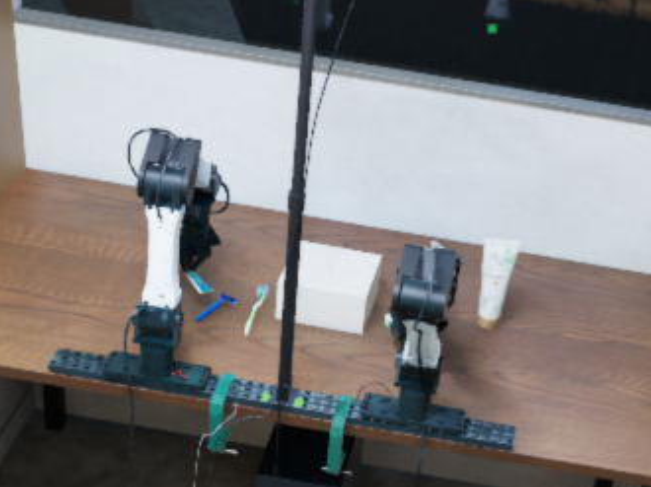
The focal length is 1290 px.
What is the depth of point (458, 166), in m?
3.02
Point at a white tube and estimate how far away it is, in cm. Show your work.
Pixel: (492, 284)
Endpoints: (494, 319), (502, 240)
Span in the image = sqrt((502 - 494)**2 + (319 - 240)**2) = 79 px
Actual span ~ 17.9 cm
Distance from the camera = focal length * actual span / span in the image = 1290 * 17.9 / 79 = 292.3 cm
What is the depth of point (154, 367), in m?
2.45
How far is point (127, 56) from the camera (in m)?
2.94
